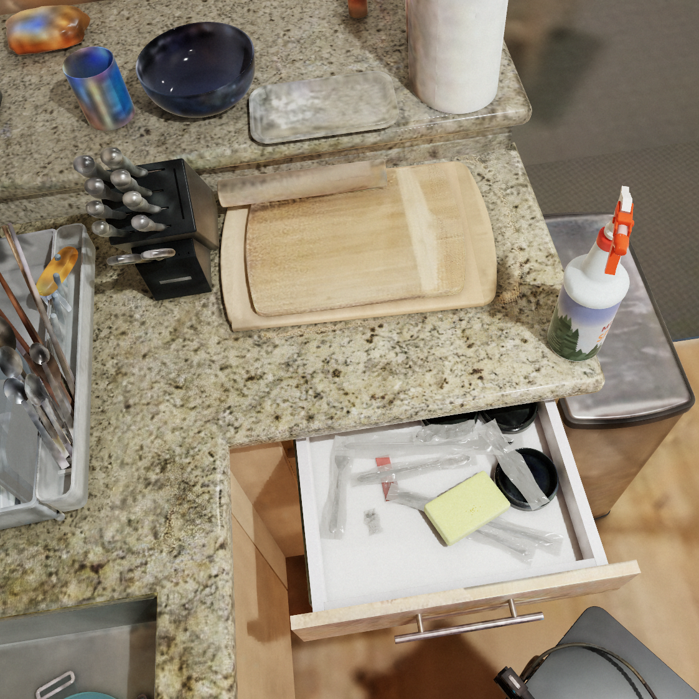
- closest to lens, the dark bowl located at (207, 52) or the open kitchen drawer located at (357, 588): The open kitchen drawer.
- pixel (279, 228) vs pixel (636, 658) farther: Pixel (279, 228).
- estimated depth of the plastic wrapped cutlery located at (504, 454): 104.4 cm.
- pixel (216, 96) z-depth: 112.8 cm.
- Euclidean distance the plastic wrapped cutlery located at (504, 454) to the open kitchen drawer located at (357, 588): 29.7 cm.
